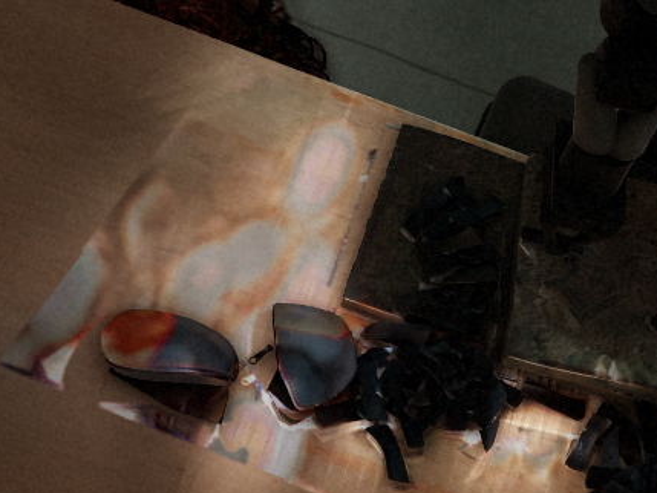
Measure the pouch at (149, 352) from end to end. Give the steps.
Physical size ≈ 12.0 cm
Edges: (101, 336), (234, 382)
Size in the image = √((234 − 101)² + (382 − 336)²) = 141 px
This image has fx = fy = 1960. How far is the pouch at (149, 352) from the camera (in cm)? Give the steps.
Depth = focal length × physical size ÷ size in the image = 1960 × 12.0 ÷ 141 = 166.8 cm
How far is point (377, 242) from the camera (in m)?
1.771
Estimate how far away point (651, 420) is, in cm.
174.7
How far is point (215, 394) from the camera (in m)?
1.661
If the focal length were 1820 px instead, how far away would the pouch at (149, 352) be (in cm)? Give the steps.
Depth = focal length × physical size ÷ size in the image = 1820 × 12.0 ÷ 141 = 154.9 cm
